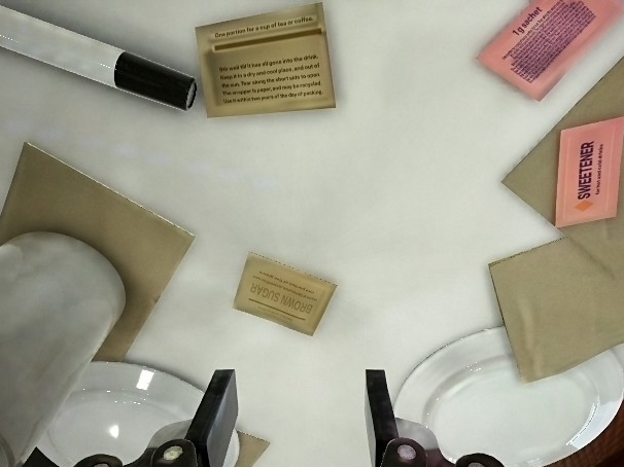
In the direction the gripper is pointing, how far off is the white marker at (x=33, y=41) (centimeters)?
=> Something like 7.5 cm.
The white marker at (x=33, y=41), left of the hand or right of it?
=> From what I can see, left.
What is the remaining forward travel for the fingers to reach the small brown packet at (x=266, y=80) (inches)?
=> Approximately 3.6 in.
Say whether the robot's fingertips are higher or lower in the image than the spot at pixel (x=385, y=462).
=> In the image, the robot's fingertips appear higher than the spot at pixel (x=385, y=462).
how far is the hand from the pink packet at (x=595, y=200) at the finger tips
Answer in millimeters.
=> Something like 206 mm.
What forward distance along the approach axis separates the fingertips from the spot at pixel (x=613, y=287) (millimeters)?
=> About 118 mm.
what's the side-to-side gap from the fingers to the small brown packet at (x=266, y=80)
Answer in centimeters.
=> Just about 2.1 cm left.
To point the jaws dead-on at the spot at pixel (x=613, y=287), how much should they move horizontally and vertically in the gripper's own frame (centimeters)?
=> Go 20.7 cm right and 1.1 cm down.
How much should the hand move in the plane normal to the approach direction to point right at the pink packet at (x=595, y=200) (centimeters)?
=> It's 17.1 cm right and 5.4 cm up.
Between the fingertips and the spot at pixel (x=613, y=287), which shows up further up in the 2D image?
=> In the 2D image, the spot at pixel (x=613, y=287) appears further up.
